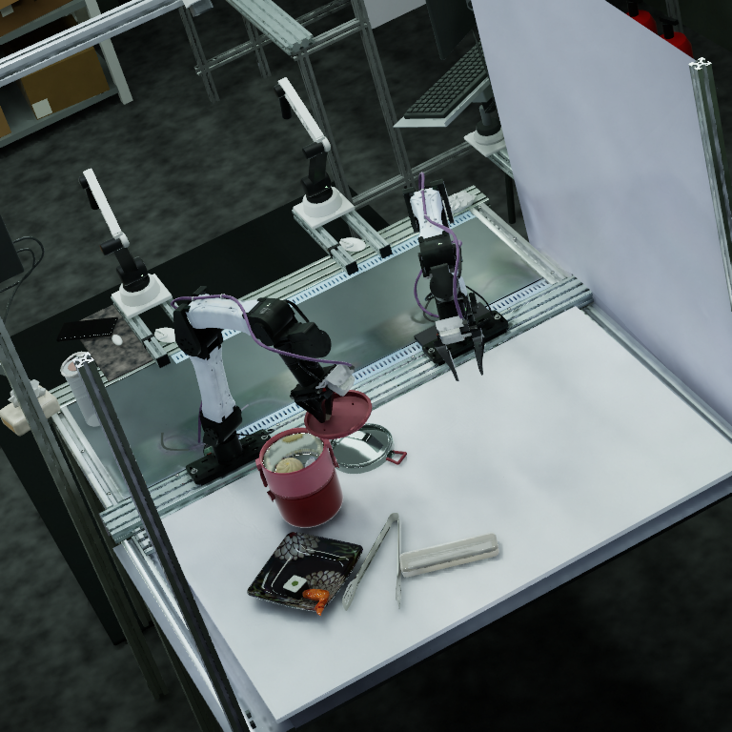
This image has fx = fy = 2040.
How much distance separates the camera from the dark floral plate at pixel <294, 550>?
That's 4.31 meters.
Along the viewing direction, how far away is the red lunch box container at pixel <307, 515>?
Roughly 4.33 meters.
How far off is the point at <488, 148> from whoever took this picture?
I'd estimate 5.07 meters.
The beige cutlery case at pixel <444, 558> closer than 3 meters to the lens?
No.
